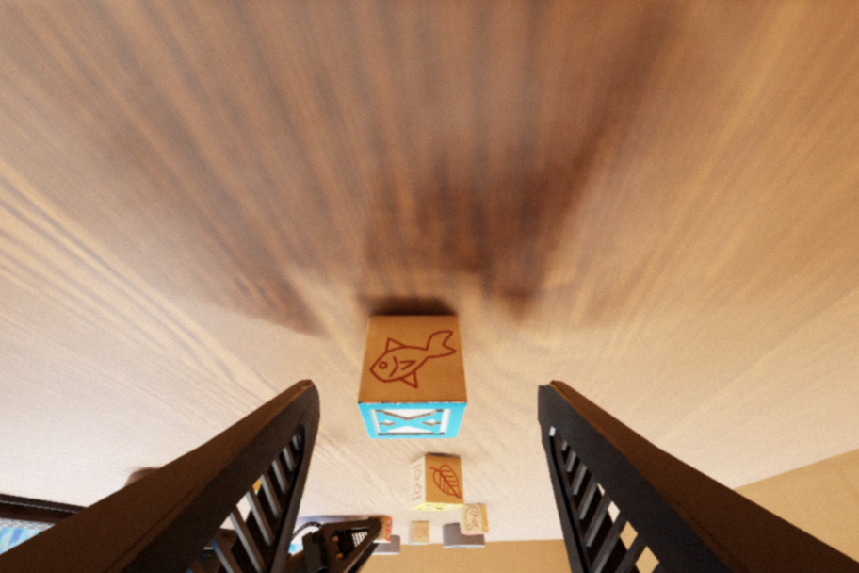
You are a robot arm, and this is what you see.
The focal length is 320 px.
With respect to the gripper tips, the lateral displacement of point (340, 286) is 0.027 m to the left.
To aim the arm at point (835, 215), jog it 0.099 m to the right and 0.054 m up.
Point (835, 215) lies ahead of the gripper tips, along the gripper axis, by 0.005 m.
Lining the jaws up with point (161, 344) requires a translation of 0.097 m to the left and 0.005 m up.
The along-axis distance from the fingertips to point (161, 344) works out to 0.021 m.
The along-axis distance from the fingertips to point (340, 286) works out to 0.012 m.
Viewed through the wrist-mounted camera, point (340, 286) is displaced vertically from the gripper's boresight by 0.032 m up.
